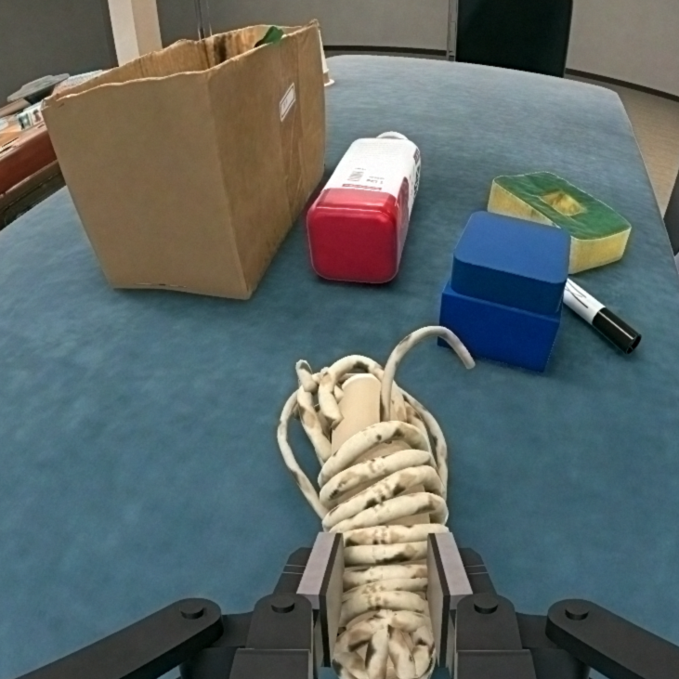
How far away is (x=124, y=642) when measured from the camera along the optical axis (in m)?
0.068

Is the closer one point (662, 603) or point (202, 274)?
point (662, 603)

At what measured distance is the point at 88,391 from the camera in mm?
261

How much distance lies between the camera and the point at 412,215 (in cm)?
38.6

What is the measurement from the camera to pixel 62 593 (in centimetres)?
16.9

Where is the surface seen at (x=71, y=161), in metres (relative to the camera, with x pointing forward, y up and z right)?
(0.262, 0.117, -0.181)

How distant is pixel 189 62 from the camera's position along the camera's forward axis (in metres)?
0.387

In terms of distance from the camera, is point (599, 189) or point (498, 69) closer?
point (599, 189)

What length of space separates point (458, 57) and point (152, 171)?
173.3cm

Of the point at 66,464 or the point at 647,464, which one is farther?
the point at 66,464

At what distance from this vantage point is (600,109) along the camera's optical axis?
2.274ft

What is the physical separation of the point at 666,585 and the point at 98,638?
0.815 feet

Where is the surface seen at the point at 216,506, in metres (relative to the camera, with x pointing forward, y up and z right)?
(0.203, -0.077, -0.058)

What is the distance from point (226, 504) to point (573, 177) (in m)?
0.467

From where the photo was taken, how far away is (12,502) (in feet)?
0.671

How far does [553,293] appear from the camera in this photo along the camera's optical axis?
21.3 centimetres

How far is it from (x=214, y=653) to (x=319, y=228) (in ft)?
0.827
